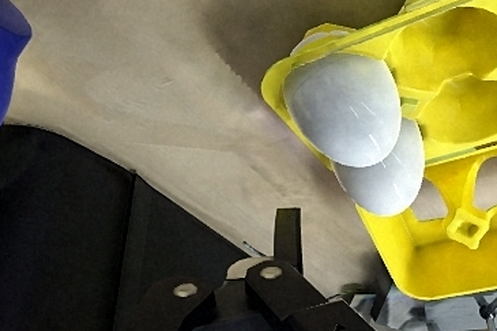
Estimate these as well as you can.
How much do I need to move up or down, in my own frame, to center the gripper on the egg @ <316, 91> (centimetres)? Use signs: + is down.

-3.4

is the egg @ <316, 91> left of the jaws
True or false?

True

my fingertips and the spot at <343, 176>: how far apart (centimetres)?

8.2

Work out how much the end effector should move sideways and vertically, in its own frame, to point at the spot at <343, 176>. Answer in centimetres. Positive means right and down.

-1.1, 1.1

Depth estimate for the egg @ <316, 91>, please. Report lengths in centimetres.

20.7

